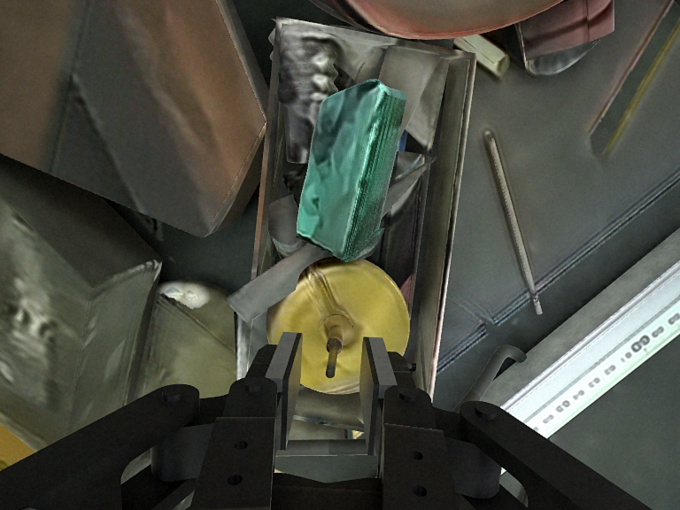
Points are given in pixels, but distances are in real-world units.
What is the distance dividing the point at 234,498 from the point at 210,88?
0.137m

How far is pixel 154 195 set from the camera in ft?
0.540

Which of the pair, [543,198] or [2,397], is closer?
[2,397]

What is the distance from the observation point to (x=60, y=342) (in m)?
0.169

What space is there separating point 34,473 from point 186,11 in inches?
5.75

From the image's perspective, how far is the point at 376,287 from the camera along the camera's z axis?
174 millimetres

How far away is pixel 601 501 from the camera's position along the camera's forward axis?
7.8cm

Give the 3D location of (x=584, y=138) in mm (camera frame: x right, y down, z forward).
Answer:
(124, -59, 215)

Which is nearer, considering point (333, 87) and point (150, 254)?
point (333, 87)

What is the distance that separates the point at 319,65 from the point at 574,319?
18.2 centimetres

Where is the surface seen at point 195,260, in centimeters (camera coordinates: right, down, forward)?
(-7.8, 0.3, 23.0)

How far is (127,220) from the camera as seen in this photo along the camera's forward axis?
0.742ft

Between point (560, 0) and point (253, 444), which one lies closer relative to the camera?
point (253, 444)

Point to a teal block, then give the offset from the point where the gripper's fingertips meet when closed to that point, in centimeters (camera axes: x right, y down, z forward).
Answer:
(343, 118), offset (0.5, -8.6, -0.2)

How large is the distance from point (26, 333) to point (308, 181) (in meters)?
0.128

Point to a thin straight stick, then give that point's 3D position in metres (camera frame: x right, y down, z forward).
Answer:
[530,286], at (0.102, 0.017, 0.228)

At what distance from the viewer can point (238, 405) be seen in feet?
0.330

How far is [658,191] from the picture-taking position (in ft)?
0.723

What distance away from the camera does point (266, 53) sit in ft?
0.683
